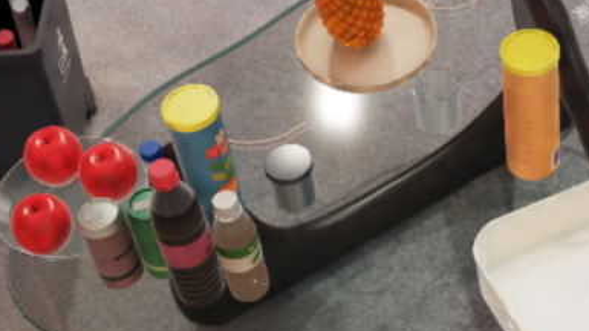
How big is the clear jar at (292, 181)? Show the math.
True size ≈ 8.9 cm
Edges: (283, 144), (300, 212)
Size in the image = √((300 - 283)² + (212 - 144)²) = 70 px
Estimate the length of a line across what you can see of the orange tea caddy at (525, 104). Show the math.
True size ≈ 6.4 cm
Edges: (503, 104), (558, 104)
Size in the image = 558 - 503 = 55 px
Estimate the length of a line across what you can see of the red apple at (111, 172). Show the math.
True size ≈ 7.4 cm
Edges: (78, 172), (137, 172)
Size in the image = 137 - 78 = 59 px
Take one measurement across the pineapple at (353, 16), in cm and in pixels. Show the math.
True size ≈ 9.0 cm
Edges: (318, 16), (383, 16)
Size in the image = 383 - 318 = 65 px
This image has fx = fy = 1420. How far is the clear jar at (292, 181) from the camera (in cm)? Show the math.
Depth = focal length · true size / size in the image = 1420 · 8.9 / 70 = 180.5 cm
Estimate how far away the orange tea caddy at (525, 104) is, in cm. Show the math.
Depth = focal length · true size / size in the image = 1420 · 6.4 / 55 = 165.2 cm
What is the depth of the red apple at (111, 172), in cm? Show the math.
Depth = focal length · true size / size in the image = 1420 · 7.4 / 59 = 178.1 cm
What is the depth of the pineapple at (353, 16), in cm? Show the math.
Depth = focal length · true size / size in the image = 1420 · 9.0 / 65 = 196.6 cm
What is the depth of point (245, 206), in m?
1.80
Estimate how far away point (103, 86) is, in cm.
255.3
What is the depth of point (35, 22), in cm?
240.8
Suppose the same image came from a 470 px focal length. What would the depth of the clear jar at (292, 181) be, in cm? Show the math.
Depth = focal length · true size / size in the image = 470 · 8.9 / 70 = 59.8 cm
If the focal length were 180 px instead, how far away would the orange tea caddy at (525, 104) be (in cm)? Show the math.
Depth = focal length · true size / size in the image = 180 · 6.4 / 55 = 20.9 cm
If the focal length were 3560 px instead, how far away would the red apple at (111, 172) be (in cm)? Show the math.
Depth = focal length · true size / size in the image = 3560 · 7.4 / 59 = 446.5 cm
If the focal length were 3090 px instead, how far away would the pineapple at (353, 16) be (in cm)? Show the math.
Depth = focal length · true size / size in the image = 3090 · 9.0 / 65 = 427.8 cm
